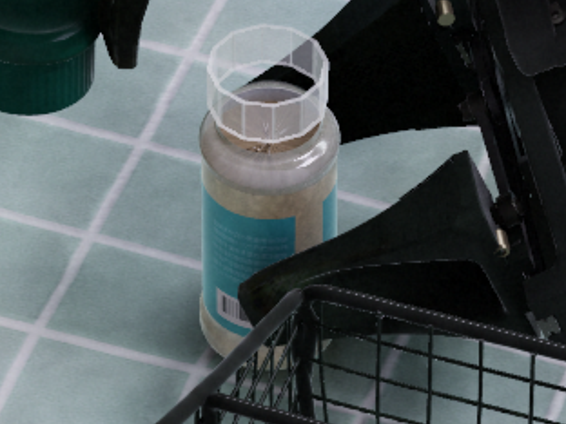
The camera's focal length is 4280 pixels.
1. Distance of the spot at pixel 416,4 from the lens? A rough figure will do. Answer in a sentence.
I'd say 1.13 m.
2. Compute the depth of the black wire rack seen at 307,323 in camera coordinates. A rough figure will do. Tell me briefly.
1.02 m from the camera.
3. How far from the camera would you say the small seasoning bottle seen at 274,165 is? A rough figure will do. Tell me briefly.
Around 1.11 m.
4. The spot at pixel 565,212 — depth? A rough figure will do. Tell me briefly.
1.08 m.
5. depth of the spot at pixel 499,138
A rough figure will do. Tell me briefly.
Roughly 1.12 m.
